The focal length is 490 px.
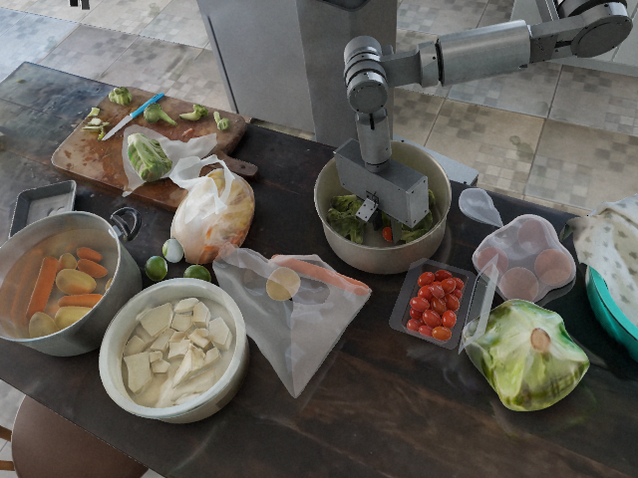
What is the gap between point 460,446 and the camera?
726mm

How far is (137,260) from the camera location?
0.969m

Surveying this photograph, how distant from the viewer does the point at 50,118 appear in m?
1.235

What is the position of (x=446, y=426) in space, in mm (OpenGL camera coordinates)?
(193, -285, -743)

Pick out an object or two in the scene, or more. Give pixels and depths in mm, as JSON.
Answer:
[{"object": "clear bag", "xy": [287, 338], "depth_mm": 805}, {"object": "clear plastic punnet", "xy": [479, 308], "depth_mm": 799}, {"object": "teal plastic basin", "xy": [622, 337], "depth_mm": 741}, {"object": "green lettuce", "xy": [531, 360], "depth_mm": 694}]

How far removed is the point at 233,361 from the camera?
731 millimetres

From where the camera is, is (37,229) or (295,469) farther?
(37,229)

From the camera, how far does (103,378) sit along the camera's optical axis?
2.400ft

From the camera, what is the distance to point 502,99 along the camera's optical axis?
2178 millimetres

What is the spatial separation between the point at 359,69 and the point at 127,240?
0.500 metres

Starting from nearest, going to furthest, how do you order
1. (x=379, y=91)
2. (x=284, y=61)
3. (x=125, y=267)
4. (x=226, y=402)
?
(x=379, y=91), (x=226, y=402), (x=125, y=267), (x=284, y=61)

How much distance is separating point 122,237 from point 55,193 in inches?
8.60

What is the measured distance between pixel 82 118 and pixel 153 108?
0.238 metres

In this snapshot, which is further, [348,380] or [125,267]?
[125,267]

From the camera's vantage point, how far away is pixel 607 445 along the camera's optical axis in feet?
2.320

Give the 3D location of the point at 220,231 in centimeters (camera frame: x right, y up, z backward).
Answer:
(-18.7, 1.4, -93.1)

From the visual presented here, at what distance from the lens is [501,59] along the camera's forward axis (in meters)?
0.656

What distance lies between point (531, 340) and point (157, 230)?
724 mm
